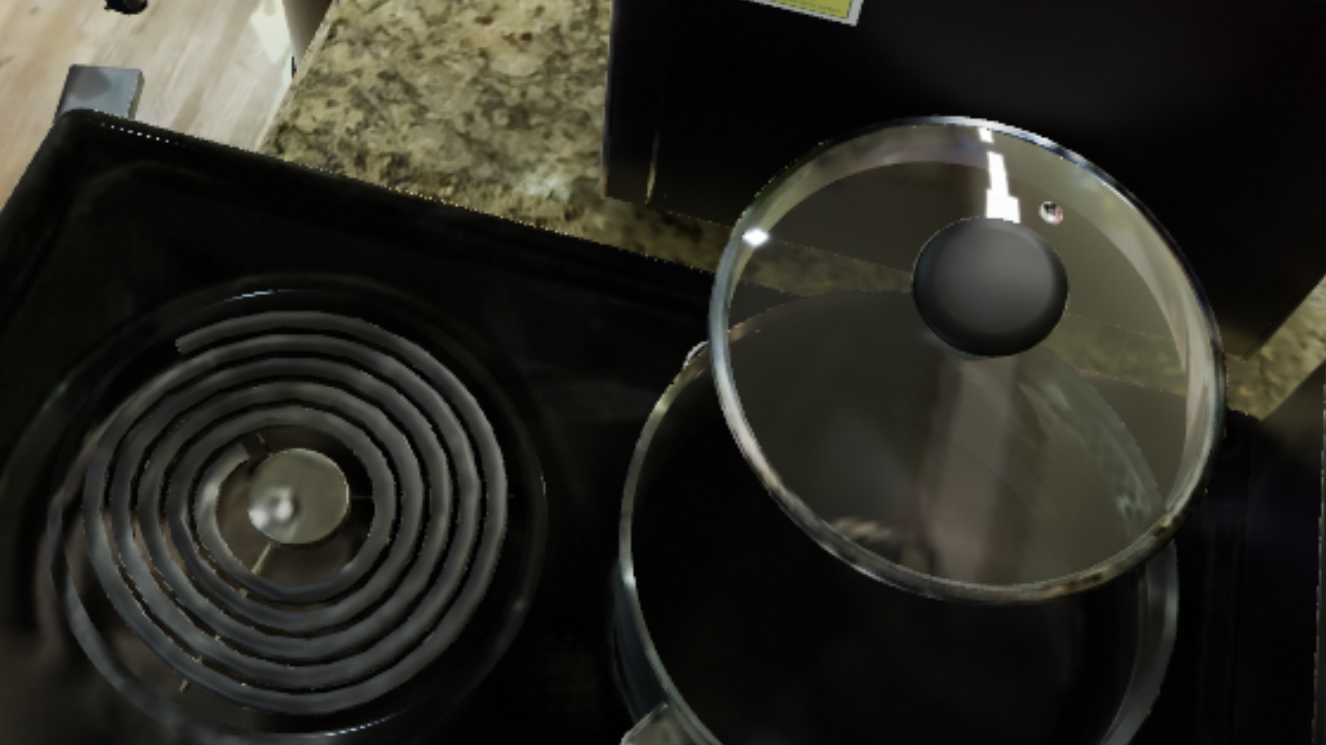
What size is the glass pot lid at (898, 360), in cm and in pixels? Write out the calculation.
Actual span ≈ 20.4 cm
Edges: (709, 360), (1226, 360)
Span in the image = 1226 - 709 = 517 px
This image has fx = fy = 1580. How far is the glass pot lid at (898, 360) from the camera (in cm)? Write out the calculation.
Depth = focal length · actual span / span in the image = 1580 · 20.4 / 517 = 62.3 cm
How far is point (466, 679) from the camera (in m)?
0.630
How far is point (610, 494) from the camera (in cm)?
67.9
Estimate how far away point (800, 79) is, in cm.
68.4
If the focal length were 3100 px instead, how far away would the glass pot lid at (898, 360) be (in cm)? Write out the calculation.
Depth = focal length · actual span / span in the image = 3100 · 20.4 / 517 = 122.3 cm
